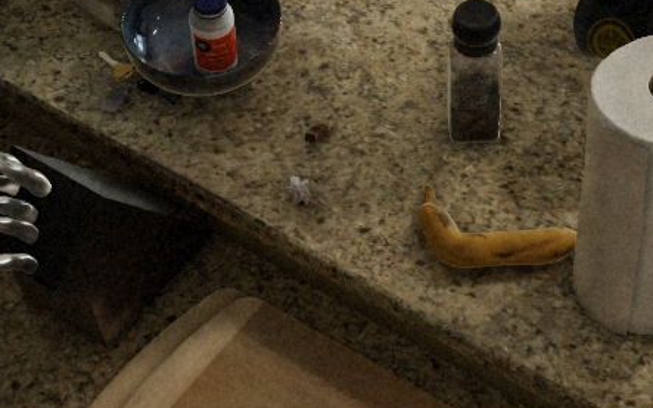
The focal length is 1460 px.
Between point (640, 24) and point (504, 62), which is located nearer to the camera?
point (640, 24)

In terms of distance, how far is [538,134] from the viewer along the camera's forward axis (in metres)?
1.634

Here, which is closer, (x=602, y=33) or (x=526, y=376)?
(x=526, y=376)

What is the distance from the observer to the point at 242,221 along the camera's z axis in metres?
1.592

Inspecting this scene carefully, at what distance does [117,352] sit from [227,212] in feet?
0.654

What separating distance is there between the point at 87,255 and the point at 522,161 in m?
0.486

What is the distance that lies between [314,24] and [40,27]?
340 millimetres

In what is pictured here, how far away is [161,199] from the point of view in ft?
5.763

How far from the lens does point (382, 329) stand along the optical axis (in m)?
1.616

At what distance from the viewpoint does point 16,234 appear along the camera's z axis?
4.832 ft

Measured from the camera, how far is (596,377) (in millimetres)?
1428

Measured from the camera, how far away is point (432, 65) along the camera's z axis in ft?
5.621

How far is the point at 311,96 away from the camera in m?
1.693

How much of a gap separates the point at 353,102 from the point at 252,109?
11.6 cm

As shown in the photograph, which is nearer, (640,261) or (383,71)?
(640,261)

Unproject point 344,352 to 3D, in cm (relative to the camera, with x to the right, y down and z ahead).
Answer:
(1.9, 15.9, 156.1)

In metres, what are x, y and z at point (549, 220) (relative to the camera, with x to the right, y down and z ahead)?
(0.238, 0.017, 1.556)
